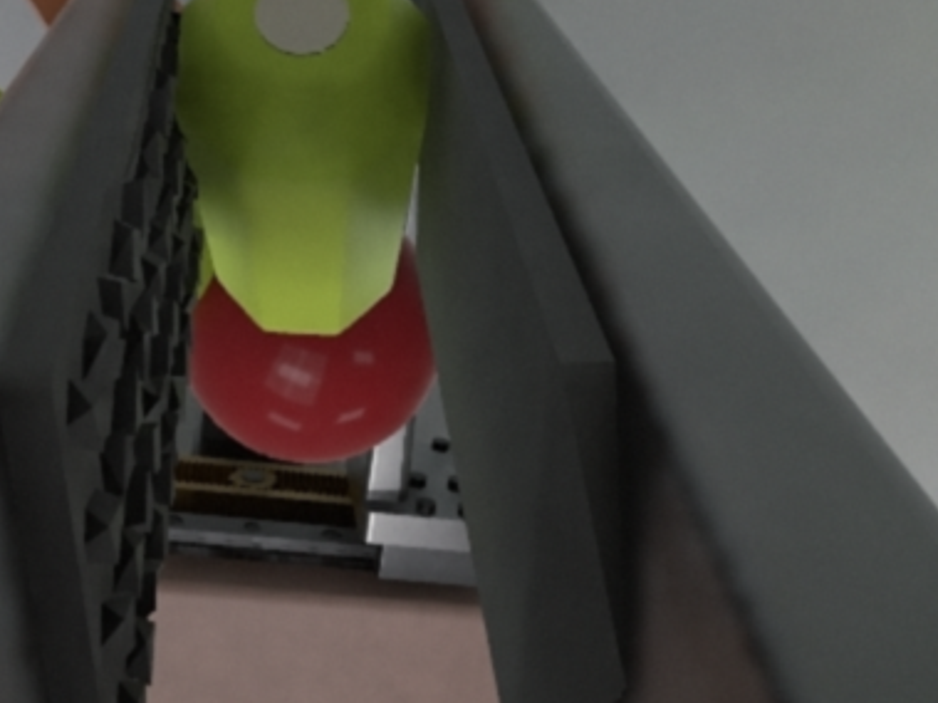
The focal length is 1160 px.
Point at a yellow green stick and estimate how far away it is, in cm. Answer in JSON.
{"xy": [313, 127], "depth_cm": 7.3}
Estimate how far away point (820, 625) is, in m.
0.030
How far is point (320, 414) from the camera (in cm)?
13.4
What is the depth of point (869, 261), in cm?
28.2
